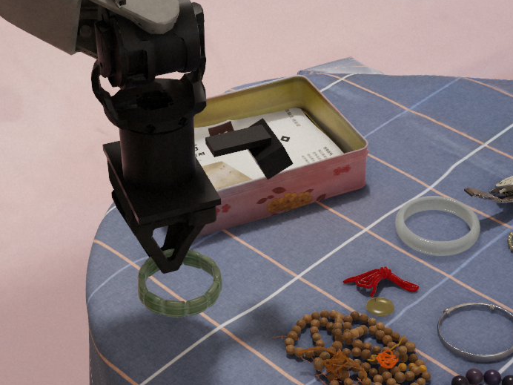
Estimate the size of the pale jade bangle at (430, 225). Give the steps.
True span ~ 7.5 cm
Endpoints: (395, 225), (480, 225)
Span in pixels = 480 - 395 = 85 px
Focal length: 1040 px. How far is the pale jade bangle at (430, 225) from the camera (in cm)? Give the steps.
Depth = focal length * true span / span in pixels = 1040 * 7.5 / 85 = 91.8 cm
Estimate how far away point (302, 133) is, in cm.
108.7
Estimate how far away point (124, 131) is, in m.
0.77
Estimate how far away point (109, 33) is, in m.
0.71
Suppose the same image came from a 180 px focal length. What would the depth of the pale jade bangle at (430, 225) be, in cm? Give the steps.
Depth = focal length * true span / span in pixels = 180 * 7.5 / 85 = 15.9 cm
